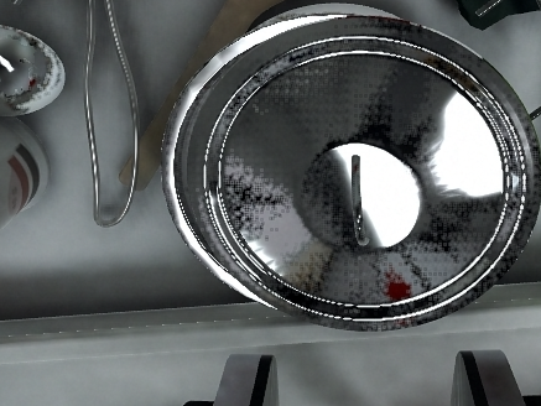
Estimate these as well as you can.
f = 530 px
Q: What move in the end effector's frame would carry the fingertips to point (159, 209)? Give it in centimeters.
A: Shift 7.4 cm to the left, 3.4 cm down and 10.9 cm forward.
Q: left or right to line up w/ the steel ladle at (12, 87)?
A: Left!
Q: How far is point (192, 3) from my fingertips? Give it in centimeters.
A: The gap is 12.6 cm.
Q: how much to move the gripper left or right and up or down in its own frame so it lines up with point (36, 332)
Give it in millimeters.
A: Aligning the claw with point (36, 332) in the gripper's frame takes 124 mm to the left and 81 mm down.
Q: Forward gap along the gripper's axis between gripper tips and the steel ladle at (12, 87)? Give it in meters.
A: Around 0.090 m forward.
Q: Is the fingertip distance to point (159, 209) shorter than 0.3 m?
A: yes
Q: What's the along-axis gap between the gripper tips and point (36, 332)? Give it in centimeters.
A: That'd be 9.6 cm.
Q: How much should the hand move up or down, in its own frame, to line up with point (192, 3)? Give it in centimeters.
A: The gripper's vertical error to point (192, 3), expressed in its own frame, is 4.4 cm up.
